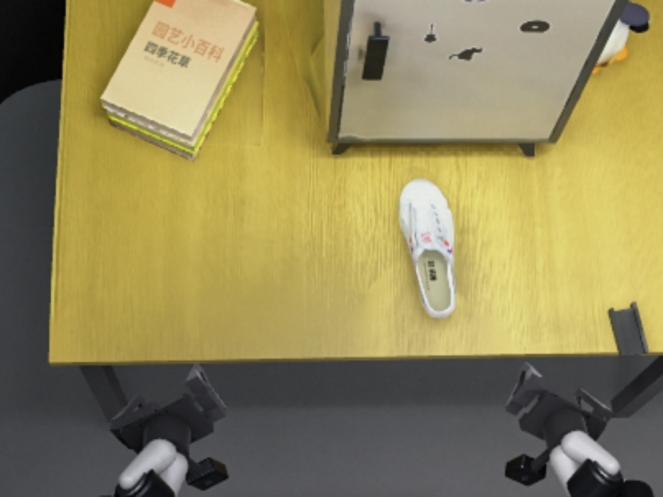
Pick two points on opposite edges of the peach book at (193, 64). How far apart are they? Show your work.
True size: about 17.0 cm
Edge pixels: (135, 35), (225, 80)
Apparent size = sqrt((225 - 135)^2 + (80 - 35)^2) = 101 px
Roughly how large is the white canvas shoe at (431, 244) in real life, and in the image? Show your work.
True size: about 25.5 cm
Edge pixels: (415, 179), (449, 314)
Apparent size = sqrt((449 - 415)^2 + (314 - 179)^2) = 139 px
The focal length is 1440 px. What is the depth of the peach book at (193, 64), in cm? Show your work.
Distance from the camera = focal length * true size / apparent size = 1440 * 17.0 / 101 = 242.4 cm
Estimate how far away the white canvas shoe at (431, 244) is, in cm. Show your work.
Distance from the camera = focal length * true size / apparent size = 1440 * 25.5 / 139 = 264.2 cm
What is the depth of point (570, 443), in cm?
183.3
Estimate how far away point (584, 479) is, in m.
1.805
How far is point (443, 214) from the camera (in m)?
2.517
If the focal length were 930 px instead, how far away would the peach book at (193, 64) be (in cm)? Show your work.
Distance from the camera = focal length * true size / apparent size = 930 * 17.0 / 101 = 156.5 cm
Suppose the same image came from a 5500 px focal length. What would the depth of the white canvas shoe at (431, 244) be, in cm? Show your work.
Distance from the camera = focal length * true size / apparent size = 5500 * 25.5 / 139 = 1009.0 cm
